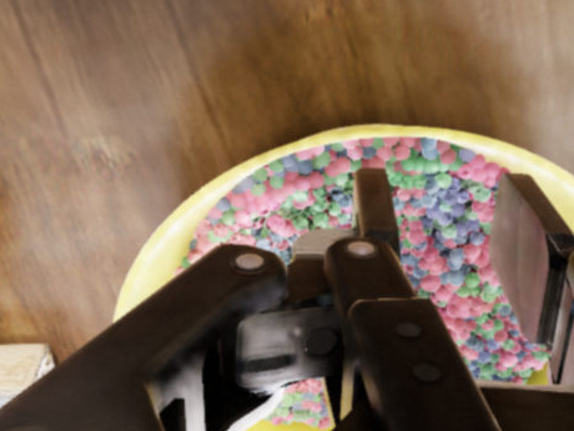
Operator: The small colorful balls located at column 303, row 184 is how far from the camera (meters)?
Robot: approximately 0.242 m
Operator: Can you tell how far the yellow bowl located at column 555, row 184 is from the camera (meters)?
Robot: approximately 0.218 m
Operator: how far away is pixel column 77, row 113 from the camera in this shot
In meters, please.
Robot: approximately 0.270 m
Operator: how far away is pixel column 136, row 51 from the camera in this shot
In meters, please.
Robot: approximately 0.258 m
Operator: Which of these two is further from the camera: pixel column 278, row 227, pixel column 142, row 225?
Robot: pixel column 142, row 225
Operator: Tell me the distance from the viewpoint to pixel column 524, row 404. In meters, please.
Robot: approximately 0.093 m
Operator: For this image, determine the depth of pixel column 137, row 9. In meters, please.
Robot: approximately 0.250 m
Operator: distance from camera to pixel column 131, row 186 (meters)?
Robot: approximately 0.286 m
